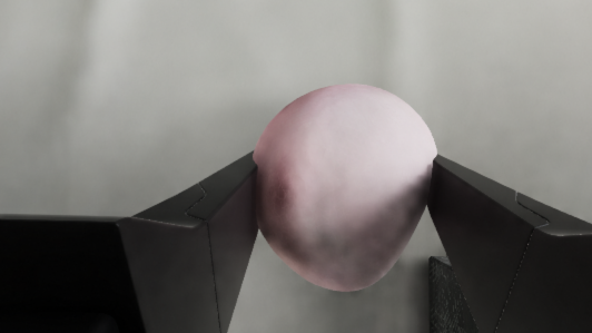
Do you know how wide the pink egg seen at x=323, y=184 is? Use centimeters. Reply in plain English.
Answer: 5.6 centimeters, roughly.
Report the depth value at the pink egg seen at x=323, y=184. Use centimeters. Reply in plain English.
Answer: Looks like 8.2 centimeters.
